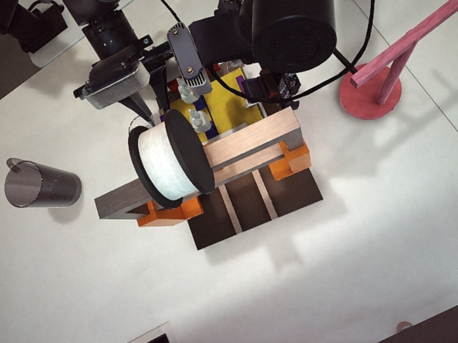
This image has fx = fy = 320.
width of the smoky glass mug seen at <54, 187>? 6.9cm
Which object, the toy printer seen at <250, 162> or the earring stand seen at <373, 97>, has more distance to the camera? The earring stand
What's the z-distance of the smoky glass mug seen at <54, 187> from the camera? 52.0cm
